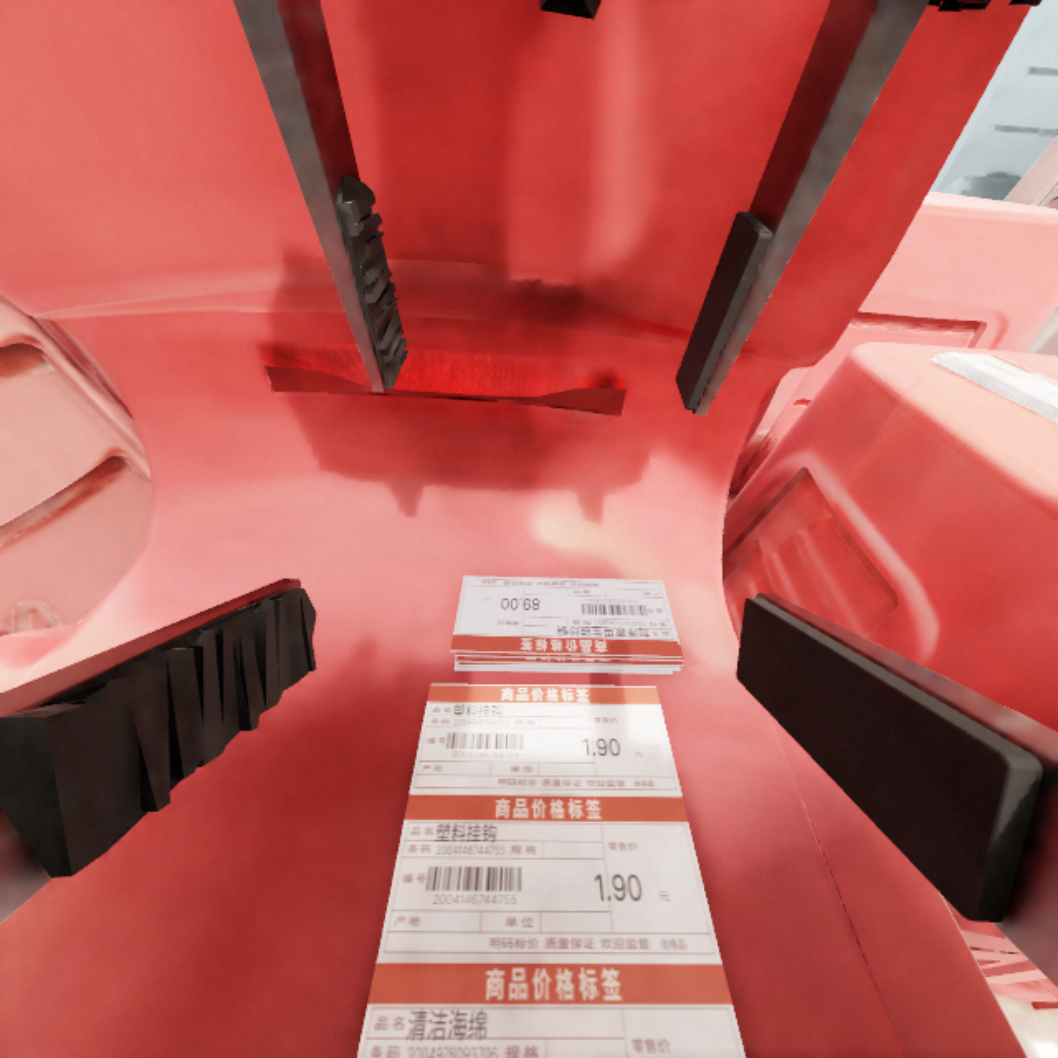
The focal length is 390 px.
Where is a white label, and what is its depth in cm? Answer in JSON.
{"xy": [604, 619], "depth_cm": 16.6}
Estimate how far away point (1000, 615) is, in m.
0.16
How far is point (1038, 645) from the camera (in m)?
0.15
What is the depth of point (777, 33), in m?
0.11
